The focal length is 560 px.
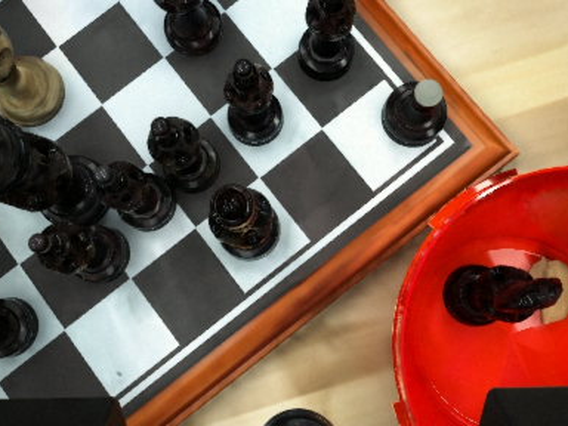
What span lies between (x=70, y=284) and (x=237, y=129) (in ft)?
0.363

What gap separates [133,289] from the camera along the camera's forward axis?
267 millimetres

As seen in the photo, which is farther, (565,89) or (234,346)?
(565,89)

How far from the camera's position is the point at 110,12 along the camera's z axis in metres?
0.287

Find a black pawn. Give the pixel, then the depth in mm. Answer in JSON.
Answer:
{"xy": [250, 79], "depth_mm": 217}

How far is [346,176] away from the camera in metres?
0.273

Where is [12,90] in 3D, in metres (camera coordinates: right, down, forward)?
(-0.127, -0.057, 0.259)

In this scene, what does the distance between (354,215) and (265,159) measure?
2.02 inches

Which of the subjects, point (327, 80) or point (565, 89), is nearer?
point (327, 80)

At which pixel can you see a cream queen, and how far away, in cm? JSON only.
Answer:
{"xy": [24, 104], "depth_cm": 26.6}

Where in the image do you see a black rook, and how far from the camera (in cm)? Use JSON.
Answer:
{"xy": [256, 225], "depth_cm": 21.3}

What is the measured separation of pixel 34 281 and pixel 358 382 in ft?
0.548

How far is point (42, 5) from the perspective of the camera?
288 mm

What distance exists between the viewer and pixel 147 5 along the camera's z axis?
0.942ft

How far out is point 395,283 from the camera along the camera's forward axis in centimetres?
28.6

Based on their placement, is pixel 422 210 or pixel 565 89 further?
pixel 565 89

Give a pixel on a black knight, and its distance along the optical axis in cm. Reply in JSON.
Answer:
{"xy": [491, 286], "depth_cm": 22.8}

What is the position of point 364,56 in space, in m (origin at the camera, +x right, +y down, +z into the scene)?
(0.040, -0.078, 0.281)

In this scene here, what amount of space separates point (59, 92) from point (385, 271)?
18.7cm

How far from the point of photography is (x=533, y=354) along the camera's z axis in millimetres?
277

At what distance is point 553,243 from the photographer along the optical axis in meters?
0.280
